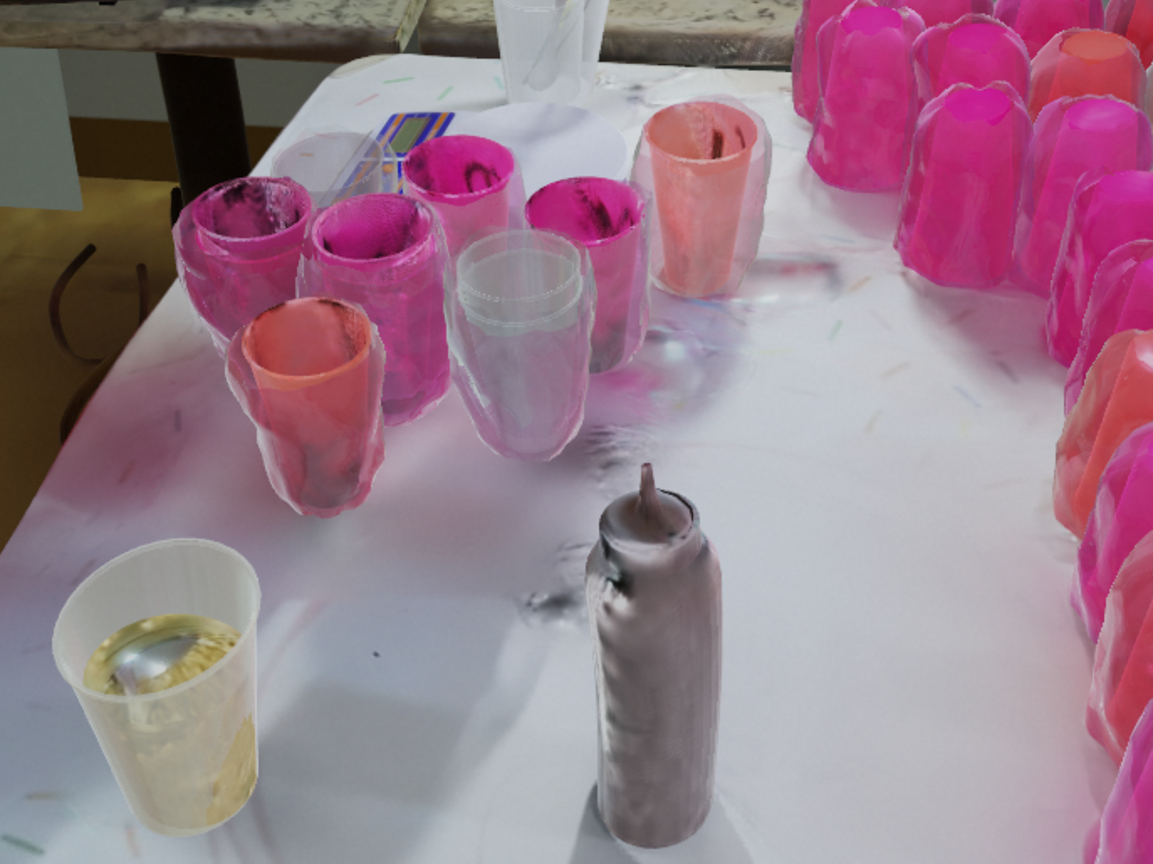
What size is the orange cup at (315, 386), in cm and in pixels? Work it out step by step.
Real size ≈ 12.9 cm
Edges: (280, 303), (365, 501)
Apparent size = sqrt((365 - 280)^2 + (501 - 303)^2) = 215 px
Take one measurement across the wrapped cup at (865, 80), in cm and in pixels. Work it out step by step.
Real size ≈ 13.7 cm
Edges: (855, 192), (873, 1)
Apparent size = sqrt((873 - 855)^2 + (192 - 1)^2) = 192 px
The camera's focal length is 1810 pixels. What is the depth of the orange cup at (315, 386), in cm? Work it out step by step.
Depth = focal length * real size / apparent size = 1810 * 12.9 / 215 = 108.6 cm
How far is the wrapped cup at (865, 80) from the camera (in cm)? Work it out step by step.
Depth = focal length * real size / apparent size = 1810 * 13.7 / 192 = 129.2 cm
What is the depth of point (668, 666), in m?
0.794
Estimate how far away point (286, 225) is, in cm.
116.1
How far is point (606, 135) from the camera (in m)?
1.339
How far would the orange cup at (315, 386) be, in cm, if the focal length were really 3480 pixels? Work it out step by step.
Depth = focal length * real size / apparent size = 3480 * 12.9 / 215 = 208.8 cm
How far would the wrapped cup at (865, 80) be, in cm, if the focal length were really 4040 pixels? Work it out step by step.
Depth = focal length * real size / apparent size = 4040 * 13.7 / 192 = 288.3 cm
